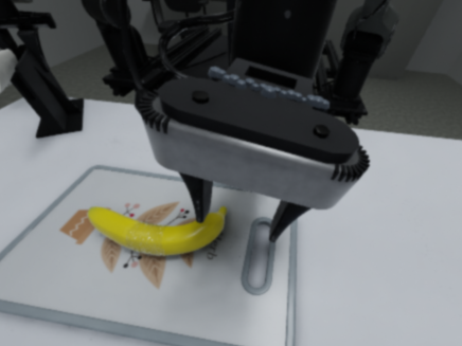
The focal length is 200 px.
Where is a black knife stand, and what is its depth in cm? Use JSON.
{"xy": [53, 122], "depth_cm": 40.5}
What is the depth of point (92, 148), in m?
0.401
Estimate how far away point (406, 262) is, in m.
0.282
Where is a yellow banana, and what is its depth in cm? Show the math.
Position in the image: (134, 229)
Opposite edges: (98, 231), (221, 231)
Size in pixels = 221 - 98 = 123 px
Physical size ≈ 15.0 cm
Depth = focal length * physical size / size in pixels = 200 * 15.0 / 123 = 24.4 cm
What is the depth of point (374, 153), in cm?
44.7
